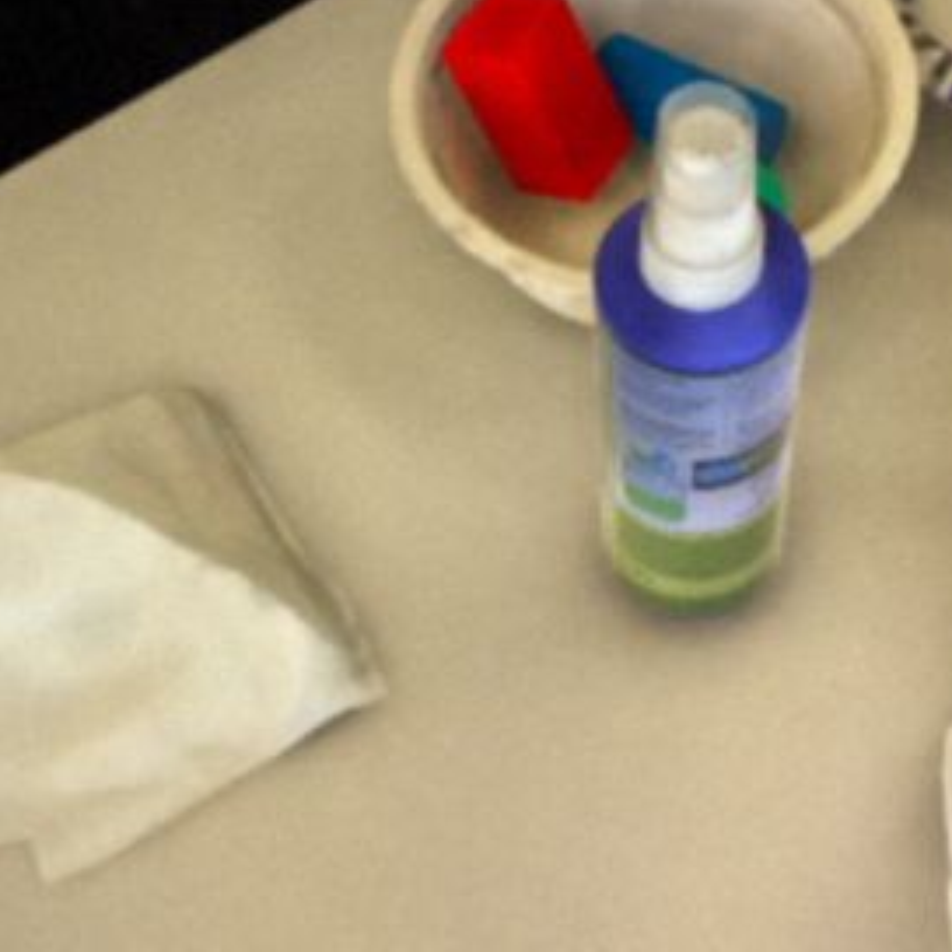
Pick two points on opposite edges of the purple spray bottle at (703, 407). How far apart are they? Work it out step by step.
Real span ≈ 4.7 cm
Edge pixels: (598, 407), (793, 407)
Span in the image = 793 - 598 = 195 px
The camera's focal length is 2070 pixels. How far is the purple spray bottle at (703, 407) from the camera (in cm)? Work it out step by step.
Distance = focal length * real span / span in the image = 2070 * 4.7 / 195 = 49.9 cm
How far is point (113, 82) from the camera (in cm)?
164.2
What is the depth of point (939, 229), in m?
0.652
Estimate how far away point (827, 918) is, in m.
0.530
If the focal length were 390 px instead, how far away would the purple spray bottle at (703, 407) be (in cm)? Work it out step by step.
Distance = focal length * real span / span in the image = 390 * 4.7 / 195 = 9.4 cm
